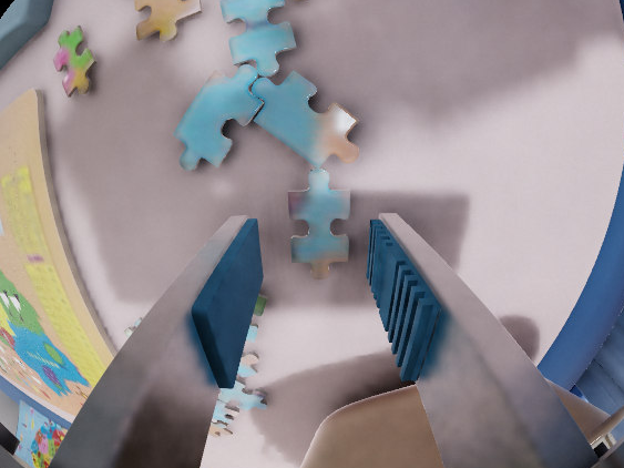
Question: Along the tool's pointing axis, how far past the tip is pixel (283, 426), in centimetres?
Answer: approximately 1.4 cm

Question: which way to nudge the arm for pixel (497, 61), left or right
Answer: right

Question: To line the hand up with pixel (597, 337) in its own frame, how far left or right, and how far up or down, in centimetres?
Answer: right: 27.2 cm / down: 10.6 cm

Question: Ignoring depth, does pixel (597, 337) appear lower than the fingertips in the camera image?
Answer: yes

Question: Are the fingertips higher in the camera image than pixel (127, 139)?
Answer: no

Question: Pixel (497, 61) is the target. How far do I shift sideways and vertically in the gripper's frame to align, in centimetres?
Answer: right: 7.1 cm / up: 7.2 cm

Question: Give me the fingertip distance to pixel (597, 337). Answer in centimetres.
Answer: approximately 29.3 cm

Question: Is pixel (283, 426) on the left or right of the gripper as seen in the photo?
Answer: left

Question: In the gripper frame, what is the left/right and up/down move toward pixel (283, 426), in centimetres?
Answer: left: 2.3 cm / down: 14.2 cm

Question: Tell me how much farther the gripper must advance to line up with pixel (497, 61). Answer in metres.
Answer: approximately 0.013 m

